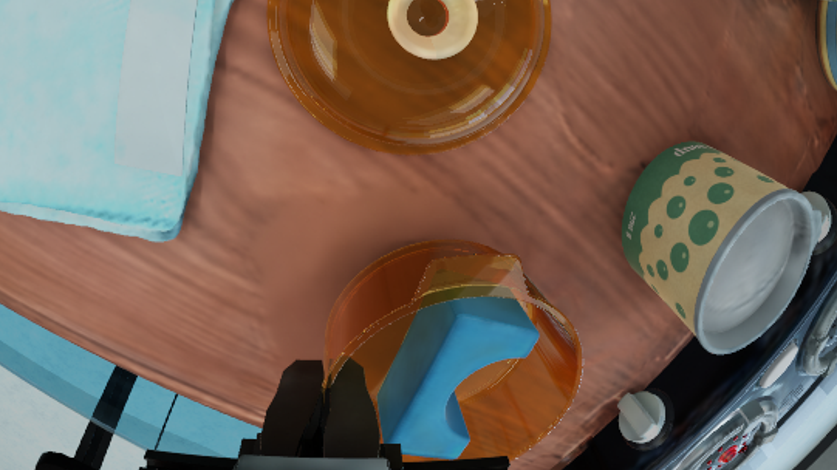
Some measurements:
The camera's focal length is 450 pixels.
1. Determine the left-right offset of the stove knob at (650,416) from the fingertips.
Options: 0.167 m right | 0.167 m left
0.167 m right
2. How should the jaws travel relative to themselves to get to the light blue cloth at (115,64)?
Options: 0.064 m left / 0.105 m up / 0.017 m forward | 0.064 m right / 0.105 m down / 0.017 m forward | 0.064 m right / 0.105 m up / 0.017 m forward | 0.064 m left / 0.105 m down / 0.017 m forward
0.064 m left / 0.105 m up / 0.017 m forward
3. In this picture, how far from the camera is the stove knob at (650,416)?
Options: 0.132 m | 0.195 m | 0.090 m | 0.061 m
0.195 m
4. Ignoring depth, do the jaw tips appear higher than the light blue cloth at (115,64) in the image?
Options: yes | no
no
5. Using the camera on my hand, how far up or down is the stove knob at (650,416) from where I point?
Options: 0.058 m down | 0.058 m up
0.058 m down
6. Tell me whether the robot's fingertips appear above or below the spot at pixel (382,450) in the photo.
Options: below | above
above
